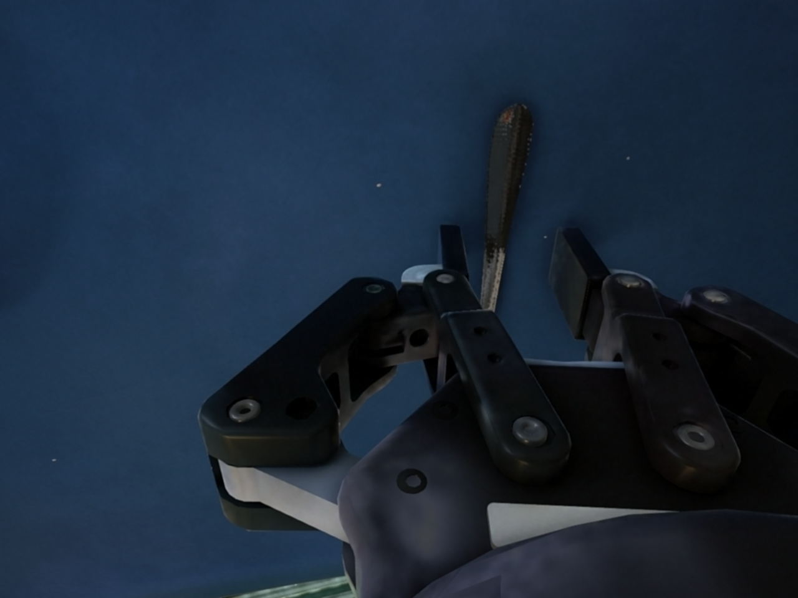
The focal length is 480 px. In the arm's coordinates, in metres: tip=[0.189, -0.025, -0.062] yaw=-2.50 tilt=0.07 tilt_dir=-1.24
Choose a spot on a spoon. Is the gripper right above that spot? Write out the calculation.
Spoon: at (516, 137)
Where the gripper would land: (503, 245)
Gap right in the picture ≈ 0.000 m
Gap up in the picture ≈ 0.038 m
Picture right, in the arm's axes = (cos(yaw), sin(yaw)) = (cos(-2.50), sin(-2.50)) = (-0.801, -0.598)
Picture up, in the arm's axes = (-sin(yaw), cos(yaw)) = (0.598, -0.801)
Move = gap right × picture right + gap up × picture up = 0.000 × (-0.801, -0.598) + 0.038 × (0.598, -0.801) = (0.023, -0.030) m
Goal = tip + move = (0.189, -0.025) + (0.023, -0.030) = (0.212, -0.055) m
Length of the move = √(0.023² + (-0.030)²) = 0.038 m
Lined up (within 0.02 m)? 0.038 ≥ 0.02, so no
